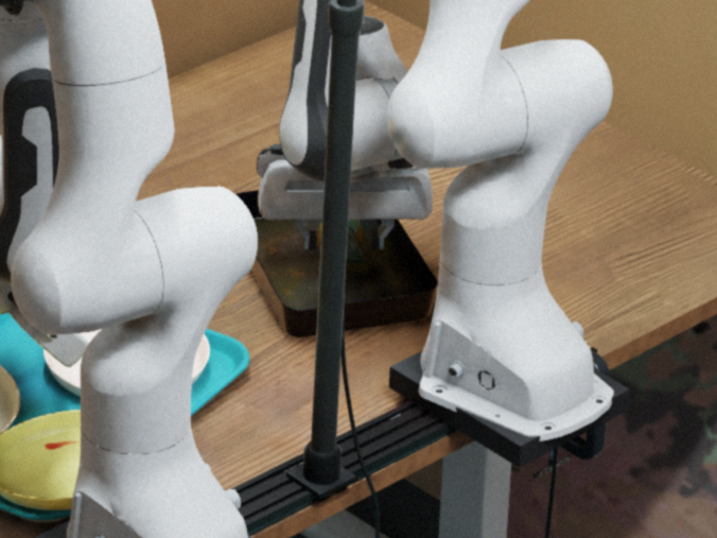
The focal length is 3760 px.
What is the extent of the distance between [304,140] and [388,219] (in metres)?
0.257

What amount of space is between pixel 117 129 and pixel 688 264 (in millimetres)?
1054

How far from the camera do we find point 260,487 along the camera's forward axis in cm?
397.9

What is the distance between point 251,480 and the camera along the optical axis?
3990 mm

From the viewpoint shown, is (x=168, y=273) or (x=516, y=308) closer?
(x=168, y=273)

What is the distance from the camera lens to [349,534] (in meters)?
5.136

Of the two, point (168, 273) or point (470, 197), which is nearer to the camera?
point (168, 273)

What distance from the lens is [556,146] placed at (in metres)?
3.974

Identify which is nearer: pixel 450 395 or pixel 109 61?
pixel 109 61

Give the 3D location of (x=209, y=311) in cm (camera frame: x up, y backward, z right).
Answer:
(-4.2, -369.3, -14.6)

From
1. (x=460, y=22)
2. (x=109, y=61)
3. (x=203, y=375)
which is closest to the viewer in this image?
(x=109, y=61)

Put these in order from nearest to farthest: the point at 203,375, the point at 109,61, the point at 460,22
the point at 109,61 < the point at 460,22 < the point at 203,375

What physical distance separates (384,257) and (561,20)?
1.576 feet

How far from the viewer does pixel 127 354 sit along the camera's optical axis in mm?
3705

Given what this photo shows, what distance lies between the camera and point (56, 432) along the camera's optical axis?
406.6 cm

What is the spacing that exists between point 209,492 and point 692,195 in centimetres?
101.5

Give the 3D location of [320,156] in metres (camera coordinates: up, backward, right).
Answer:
(0.123, -4.127, -0.041)

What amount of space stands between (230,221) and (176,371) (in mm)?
160

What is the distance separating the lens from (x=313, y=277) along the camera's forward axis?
4355mm

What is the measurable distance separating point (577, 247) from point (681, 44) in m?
0.303

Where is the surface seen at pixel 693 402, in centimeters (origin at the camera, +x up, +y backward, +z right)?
(-17.1, -480.4, 42.8)

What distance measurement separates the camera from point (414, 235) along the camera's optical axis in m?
4.460

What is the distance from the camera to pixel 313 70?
4107mm
